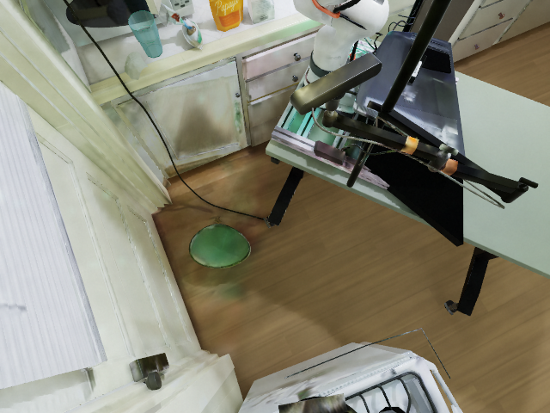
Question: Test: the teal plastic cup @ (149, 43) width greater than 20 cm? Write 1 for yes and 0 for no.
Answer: 0

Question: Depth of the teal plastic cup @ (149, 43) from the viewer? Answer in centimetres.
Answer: 123

